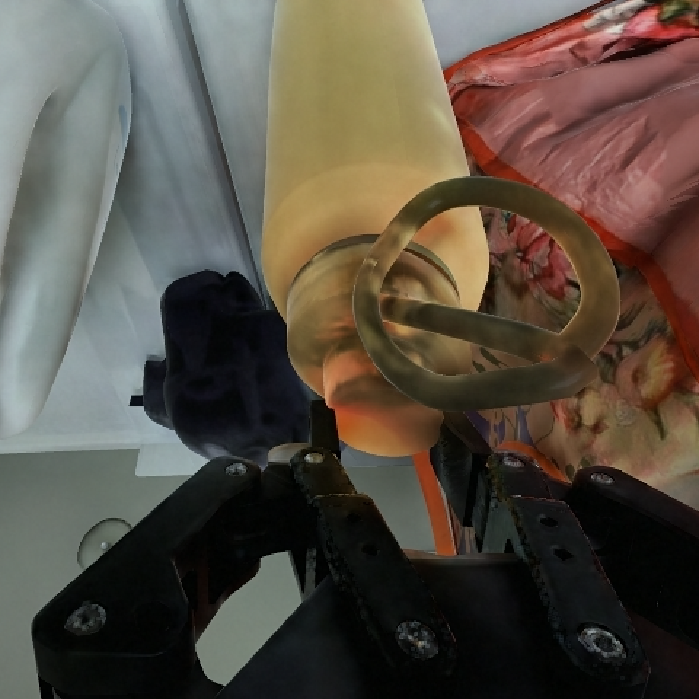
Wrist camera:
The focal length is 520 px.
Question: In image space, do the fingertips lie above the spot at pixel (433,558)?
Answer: Yes

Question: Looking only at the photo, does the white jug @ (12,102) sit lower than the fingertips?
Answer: No

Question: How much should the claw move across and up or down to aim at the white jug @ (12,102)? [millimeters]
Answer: Left by 144 mm, up by 109 mm

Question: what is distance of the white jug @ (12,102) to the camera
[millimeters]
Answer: About 215 mm

